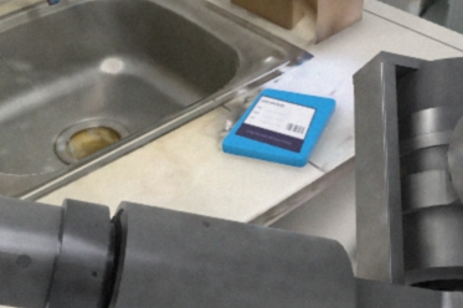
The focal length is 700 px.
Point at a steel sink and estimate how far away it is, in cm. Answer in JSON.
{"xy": [34, 91], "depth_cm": 112.1}
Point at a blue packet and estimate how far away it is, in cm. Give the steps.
Location: (281, 126)
Edges: (241, 118), (322, 134)
Size in pixels = sqrt((322 - 241)**2 + (134 - 118)**2) = 83 px
Real size ~ 9.2 cm
Distance from the camera = focal length * real size / size in pixels = 700 * 9.2 / 83 = 77.6 cm
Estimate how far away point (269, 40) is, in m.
0.964
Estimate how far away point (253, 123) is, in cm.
78.9
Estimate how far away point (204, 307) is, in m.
0.286
